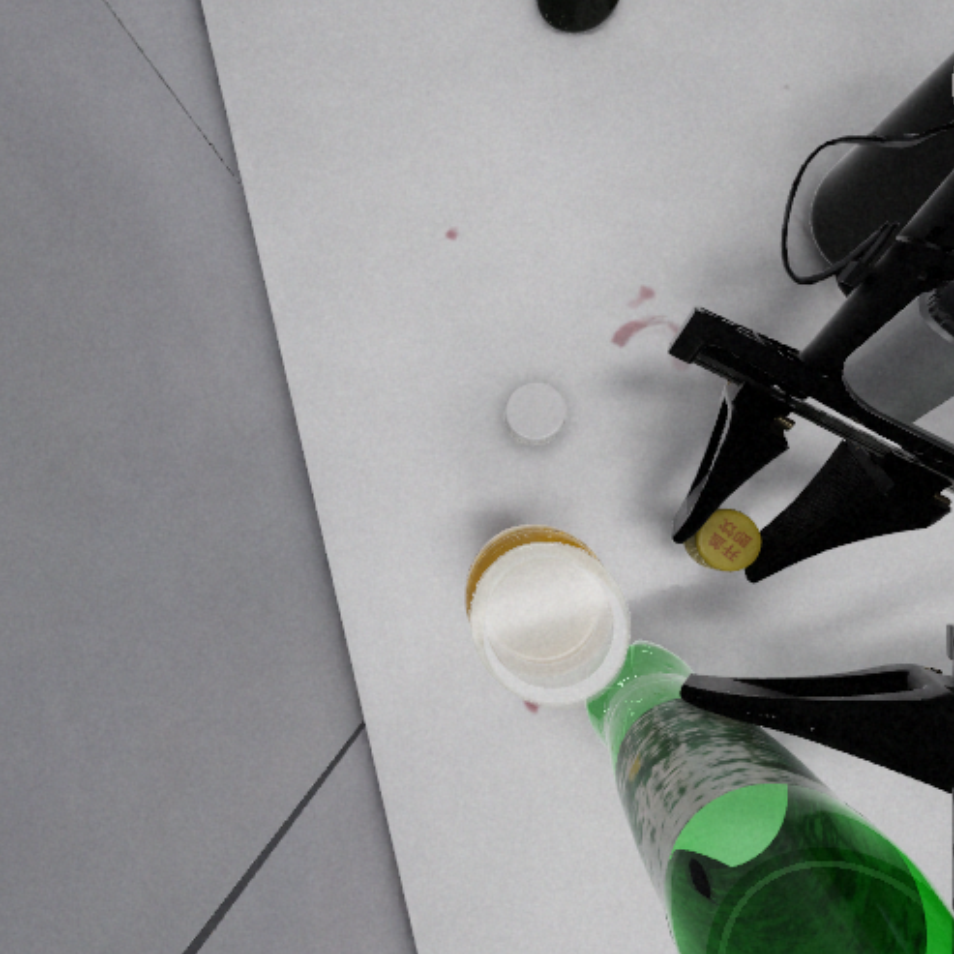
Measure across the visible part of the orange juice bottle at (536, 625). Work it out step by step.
Physical size: about 4.2 cm
Opposite edges: (489, 673), (601, 561)
Apparent size = sqrt((601 - 489)^2 + (673 - 561)^2) = 158 px
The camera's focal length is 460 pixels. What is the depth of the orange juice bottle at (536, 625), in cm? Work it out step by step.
Depth = focal length * physical size / apparent size = 460 * 4.2 / 158 = 12.2 cm
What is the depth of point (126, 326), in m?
0.18
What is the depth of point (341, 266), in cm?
33.0
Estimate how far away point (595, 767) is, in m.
0.27
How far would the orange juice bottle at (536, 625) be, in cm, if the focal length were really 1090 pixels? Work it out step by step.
Depth = focal length * physical size / apparent size = 1090 * 4.2 / 158 = 29.0 cm
